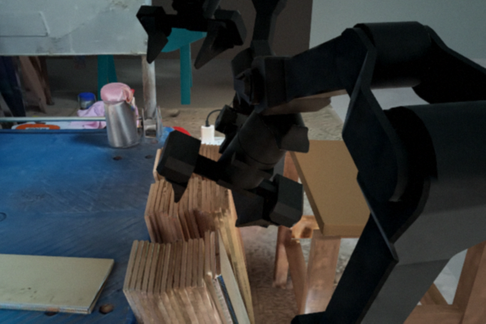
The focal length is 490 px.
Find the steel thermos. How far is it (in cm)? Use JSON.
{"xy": [126, 135], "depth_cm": 114.5}
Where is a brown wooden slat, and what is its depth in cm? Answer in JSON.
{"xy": [169, 291], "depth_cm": 60.7}
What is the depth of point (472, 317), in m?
0.690
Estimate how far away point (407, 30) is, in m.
0.284
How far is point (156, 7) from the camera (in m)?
0.818
